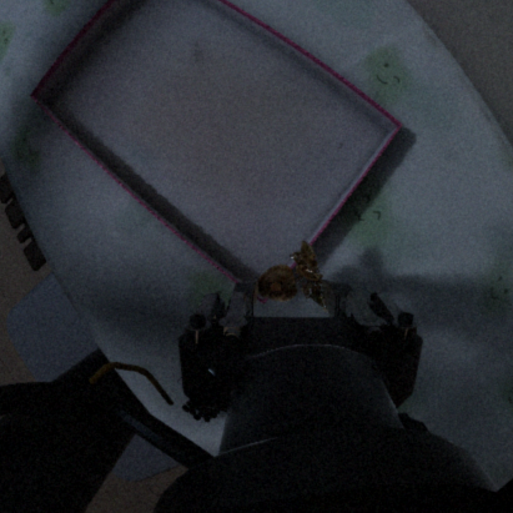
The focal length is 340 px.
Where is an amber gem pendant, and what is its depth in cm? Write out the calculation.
Position in the image: (283, 280)
Edges: (292, 298), (305, 242)
Span in pixels = sqrt((305 - 292)**2 + (298 - 242)**2) = 57 px
Physical span ~ 4.0 cm
Depth = focal length * physical span / span in pixels = 340 * 4.0 / 57 = 23.9 cm
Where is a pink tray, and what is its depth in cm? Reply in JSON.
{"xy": [220, 161], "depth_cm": 29.9}
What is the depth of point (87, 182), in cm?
30.0
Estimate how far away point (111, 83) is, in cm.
29.9
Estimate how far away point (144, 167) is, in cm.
29.8
